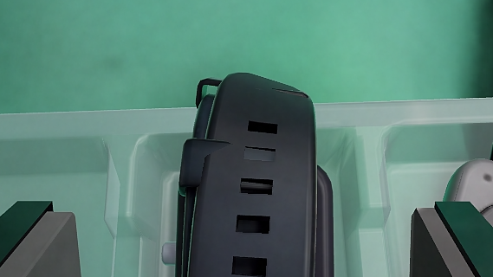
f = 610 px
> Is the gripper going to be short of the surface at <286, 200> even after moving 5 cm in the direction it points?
no
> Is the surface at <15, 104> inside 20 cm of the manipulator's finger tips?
yes
